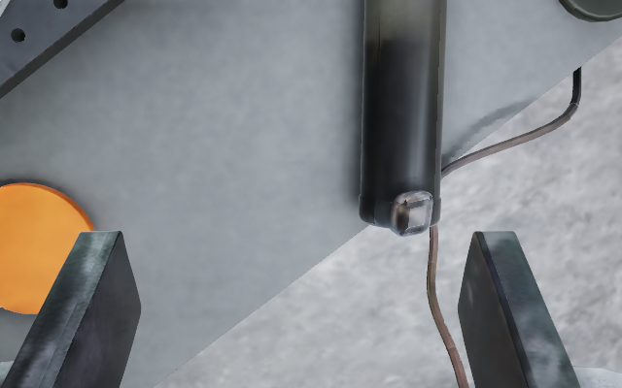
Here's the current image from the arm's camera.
**Along the direction of approach, how far does the spot at pixel [15, 219] lie ahead of the tips? I need it in centimeters.**
~14.3 cm

**Estimate how far the dark cylinder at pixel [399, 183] sits to the left or right of the gripper tips. I need it in centimeters.**
Right: 4.4 cm

**Is the spot at pixel [183, 210] positioned less than 50 cm from the arm's fingertips?**
Yep

